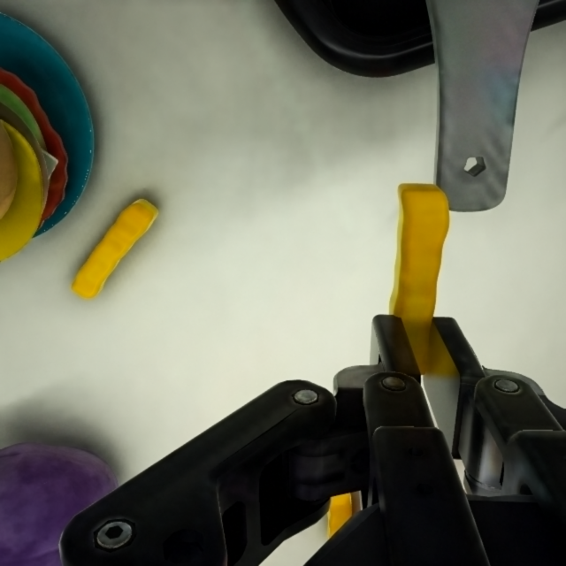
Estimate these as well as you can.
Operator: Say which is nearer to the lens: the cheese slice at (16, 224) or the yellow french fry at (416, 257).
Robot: the yellow french fry
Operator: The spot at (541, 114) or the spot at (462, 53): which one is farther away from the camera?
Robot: the spot at (541, 114)
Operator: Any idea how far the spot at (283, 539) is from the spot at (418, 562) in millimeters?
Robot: 50 millimetres
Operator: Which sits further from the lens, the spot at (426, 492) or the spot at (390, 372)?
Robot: the spot at (390, 372)
